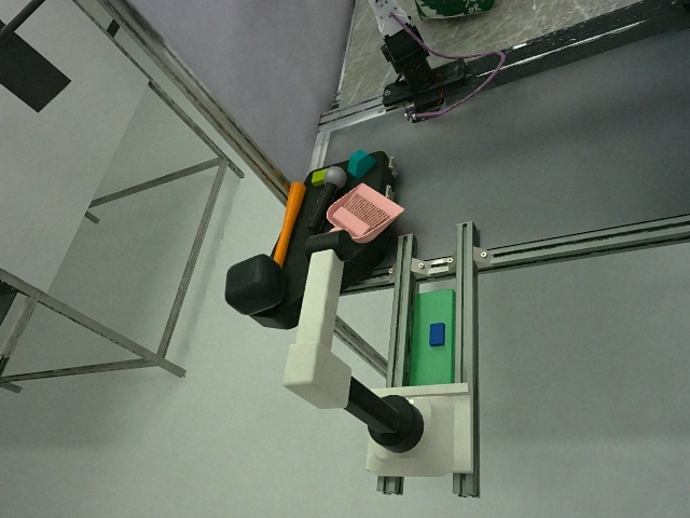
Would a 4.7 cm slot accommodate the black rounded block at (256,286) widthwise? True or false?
false
